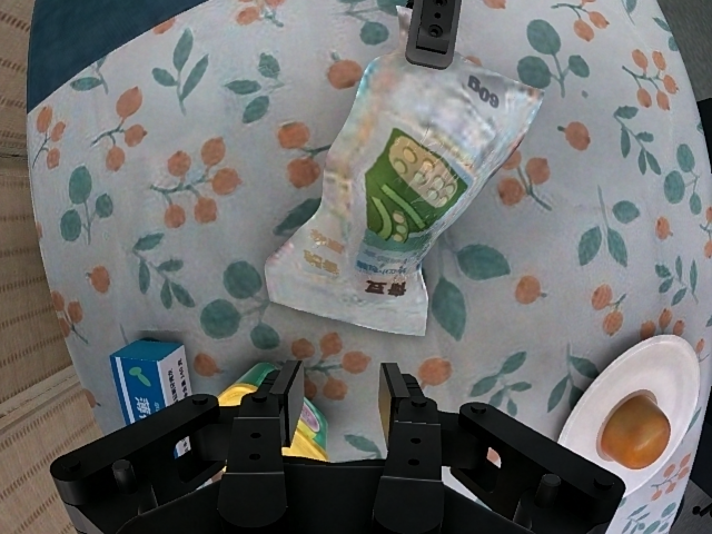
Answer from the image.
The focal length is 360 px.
need distance the amber jelly at (623,441) to point (396,332)
A rough figure will do.
=> About 0.25 m
In three-dimensional space, how far apart are point (480,88) and point (144,532)? A rough figure will do.
=> About 0.21 m
what is distance of point (396,332) to the camera
A rough figure will do.
=> About 0.26 m
What is the distance between the camera and the amber jelly at (623,441)? A rough figure will do.
=> About 0.24 m
